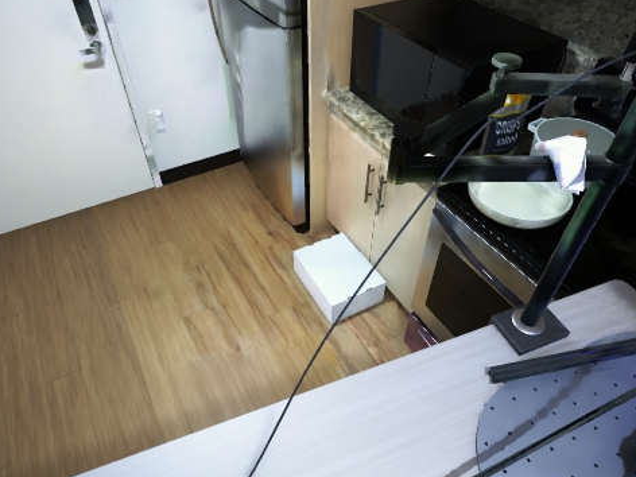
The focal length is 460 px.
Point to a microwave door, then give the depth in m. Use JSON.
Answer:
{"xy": [400, 65], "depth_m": 1.649}

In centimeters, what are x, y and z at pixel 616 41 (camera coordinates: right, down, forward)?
(94.7, -62.6, 148.6)

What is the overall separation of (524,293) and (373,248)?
3.177ft

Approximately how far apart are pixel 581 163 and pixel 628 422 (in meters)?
0.404

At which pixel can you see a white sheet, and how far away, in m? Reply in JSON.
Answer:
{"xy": [569, 175], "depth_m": 0.530}

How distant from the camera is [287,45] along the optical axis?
6.065 feet

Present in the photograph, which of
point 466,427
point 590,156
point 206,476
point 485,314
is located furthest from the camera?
point 485,314

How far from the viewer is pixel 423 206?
1.712 meters

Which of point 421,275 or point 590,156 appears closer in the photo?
point 590,156

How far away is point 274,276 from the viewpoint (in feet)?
7.813

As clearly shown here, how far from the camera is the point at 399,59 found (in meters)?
1.645

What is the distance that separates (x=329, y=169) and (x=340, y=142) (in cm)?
22.3

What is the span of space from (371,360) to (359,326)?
0.596 ft

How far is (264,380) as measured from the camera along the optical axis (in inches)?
77.43

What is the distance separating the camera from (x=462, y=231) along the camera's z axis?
1.405 meters

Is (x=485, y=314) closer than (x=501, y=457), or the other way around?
(x=501, y=457)

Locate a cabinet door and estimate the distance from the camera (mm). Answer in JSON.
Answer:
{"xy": [349, 201], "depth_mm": 2233}

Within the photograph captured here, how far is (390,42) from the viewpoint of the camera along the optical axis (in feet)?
5.436

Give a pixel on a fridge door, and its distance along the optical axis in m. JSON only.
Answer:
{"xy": [262, 47], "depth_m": 2.024}

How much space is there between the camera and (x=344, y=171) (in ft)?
7.135

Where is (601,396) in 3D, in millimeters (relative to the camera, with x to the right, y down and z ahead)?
(424, 237, 697)
